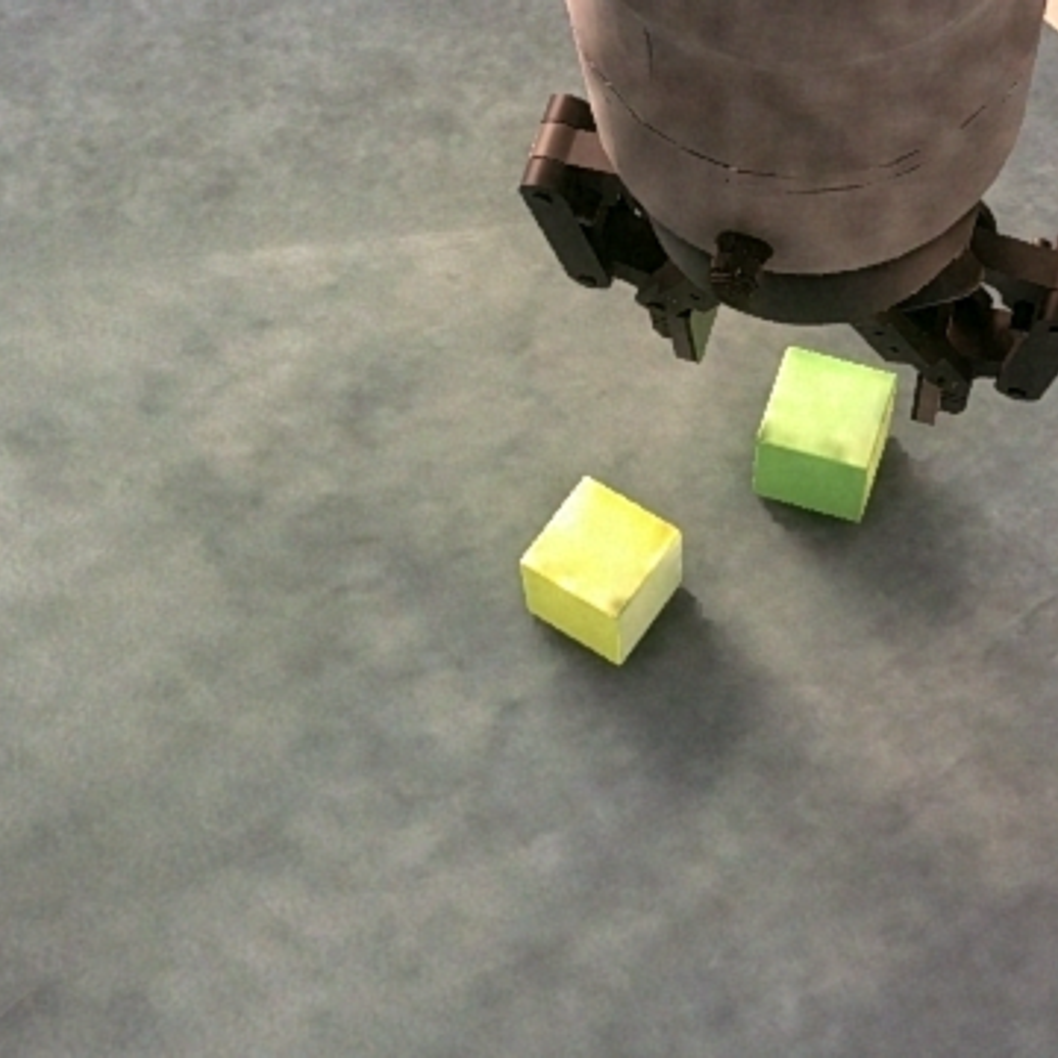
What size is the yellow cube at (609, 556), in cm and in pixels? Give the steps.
Physical size ~ 4.6 cm
Edges: (561, 629), (642, 508)
Apparent size = sqrt((642 - 561)**2 + (629 - 508)**2) = 146 px
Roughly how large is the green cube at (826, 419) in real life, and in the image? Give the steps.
Physical size ~ 4.7 cm
Edges: (802, 505), (843, 361)
Apparent size = sqrt((843 - 802)**2 + (505 - 361)**2) = 150 px
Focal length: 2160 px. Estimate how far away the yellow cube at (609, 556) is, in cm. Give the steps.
Distance = focal length * physical size / apparent size = 2160 * 4.6 / 146 = 68.1 cm
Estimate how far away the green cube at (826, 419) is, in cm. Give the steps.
Distance = focal length * physical size / apparent size = 2160 * 4.7 / 150 = 67.7 cm
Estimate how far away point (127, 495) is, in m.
0.674
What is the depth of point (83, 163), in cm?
72.9
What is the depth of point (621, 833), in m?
0.629
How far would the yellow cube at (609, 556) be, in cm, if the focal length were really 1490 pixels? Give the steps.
Distance = focal length * physical size / apparent size = 1490 * 4.6 / 146 = 46.9 cm
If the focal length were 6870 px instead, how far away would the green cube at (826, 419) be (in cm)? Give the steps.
Distance = focal length * physical size / apparent size = 6870 * 4.7 / 150 = 215.3 cm
